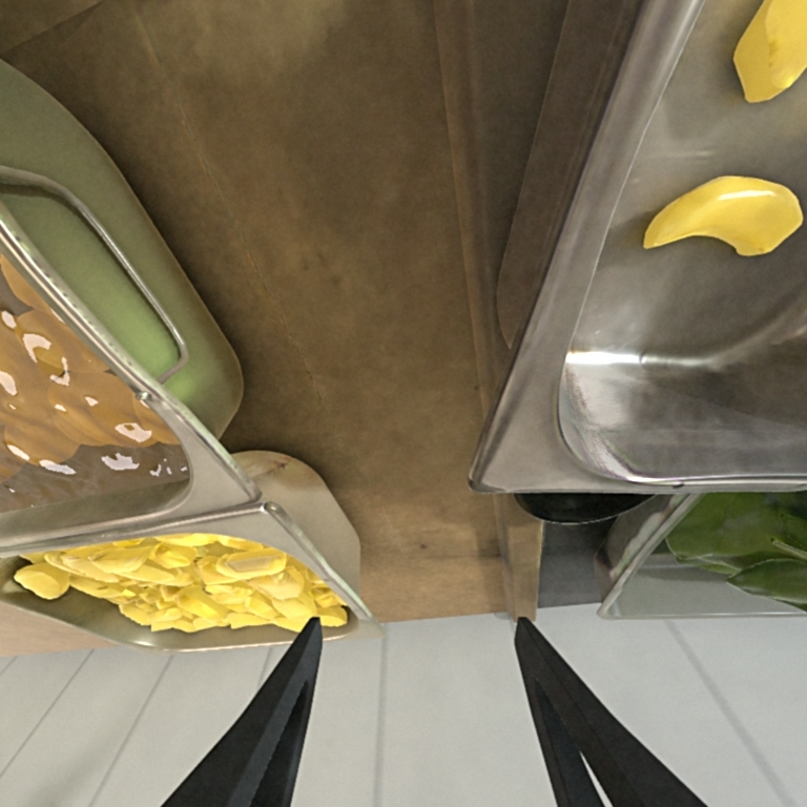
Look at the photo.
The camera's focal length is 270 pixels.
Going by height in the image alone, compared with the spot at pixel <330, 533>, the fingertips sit lower.
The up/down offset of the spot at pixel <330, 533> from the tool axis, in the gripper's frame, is 95 mm down.
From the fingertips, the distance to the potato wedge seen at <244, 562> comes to 191 mm.
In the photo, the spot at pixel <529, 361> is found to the right of the gripper.
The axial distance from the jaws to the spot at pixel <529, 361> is 17 mm.
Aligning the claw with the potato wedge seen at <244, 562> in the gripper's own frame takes 137 mm left and 84 mm down.
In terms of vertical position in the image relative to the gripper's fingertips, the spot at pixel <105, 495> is further up.
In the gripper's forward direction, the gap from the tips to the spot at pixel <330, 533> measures 148 mm.
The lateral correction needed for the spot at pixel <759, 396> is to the right.
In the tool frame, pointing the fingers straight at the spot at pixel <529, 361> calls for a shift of 34 mm right and 93 mm up.
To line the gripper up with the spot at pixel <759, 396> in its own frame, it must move 59 mm up.
